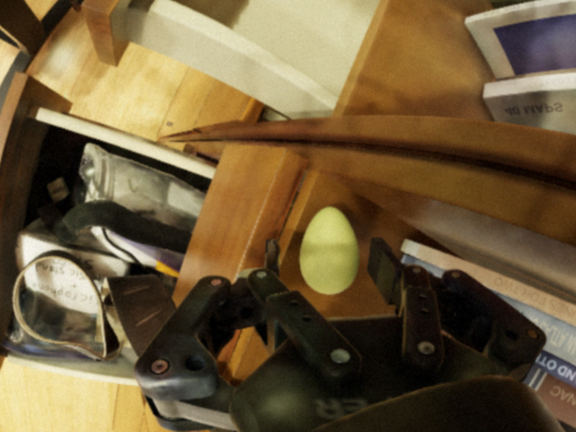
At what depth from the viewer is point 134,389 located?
1.200 ft

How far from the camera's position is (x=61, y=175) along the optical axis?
30.1 cm

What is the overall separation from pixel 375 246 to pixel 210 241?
0.455 feet

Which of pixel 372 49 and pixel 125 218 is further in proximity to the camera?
pixel 125 218

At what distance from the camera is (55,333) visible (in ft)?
0.84

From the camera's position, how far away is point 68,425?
1059 millimetres

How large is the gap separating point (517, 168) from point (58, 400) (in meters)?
1.89

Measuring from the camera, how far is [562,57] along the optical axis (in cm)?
19.0

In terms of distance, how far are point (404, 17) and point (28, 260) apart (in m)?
0.43

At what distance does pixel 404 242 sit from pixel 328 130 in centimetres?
12.0

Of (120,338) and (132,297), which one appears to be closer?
(132,297)

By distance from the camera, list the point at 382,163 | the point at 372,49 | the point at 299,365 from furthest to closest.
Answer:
the point at 372,49 → the point at 382,163 → the point at 299,365

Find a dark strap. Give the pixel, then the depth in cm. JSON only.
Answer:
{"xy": [128, 229], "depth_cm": 25.6}

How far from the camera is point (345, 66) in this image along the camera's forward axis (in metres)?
0.29

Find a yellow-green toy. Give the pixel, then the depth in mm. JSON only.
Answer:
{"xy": [319, 265], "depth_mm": 162}

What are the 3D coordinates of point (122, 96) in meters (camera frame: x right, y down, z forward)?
(-0.637, -0.479, 0.968)

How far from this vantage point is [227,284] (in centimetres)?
11.2

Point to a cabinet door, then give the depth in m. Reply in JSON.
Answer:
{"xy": [171, 124], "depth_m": 0.763}

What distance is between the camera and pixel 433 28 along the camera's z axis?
0.674 feet

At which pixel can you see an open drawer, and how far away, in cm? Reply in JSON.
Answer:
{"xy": [11, 188], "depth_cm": 21.6}

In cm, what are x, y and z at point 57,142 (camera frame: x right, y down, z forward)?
(-28.9, -10.1, 28.8)
